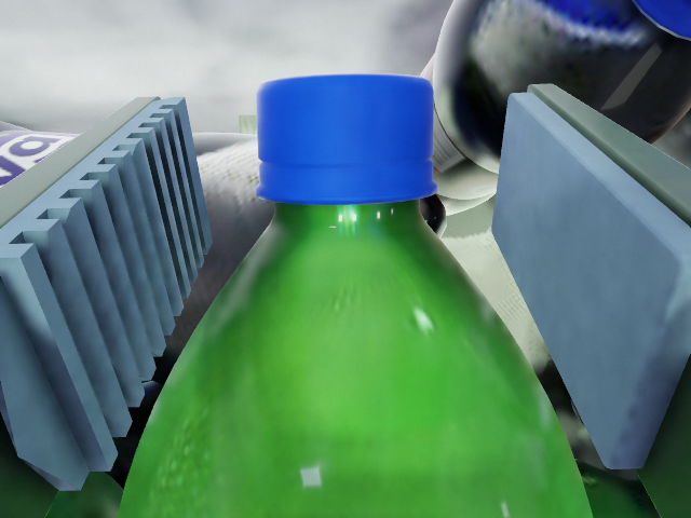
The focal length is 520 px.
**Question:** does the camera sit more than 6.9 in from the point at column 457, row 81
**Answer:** No.

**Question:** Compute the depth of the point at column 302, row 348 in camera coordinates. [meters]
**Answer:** 0.074 m.

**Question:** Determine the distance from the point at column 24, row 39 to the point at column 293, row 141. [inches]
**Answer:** 5.5 in.

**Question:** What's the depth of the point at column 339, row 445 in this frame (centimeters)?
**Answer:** 6.9 cm.

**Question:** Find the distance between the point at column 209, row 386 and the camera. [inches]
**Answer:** 3.1 in.

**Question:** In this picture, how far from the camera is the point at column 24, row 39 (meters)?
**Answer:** 0.166 m.

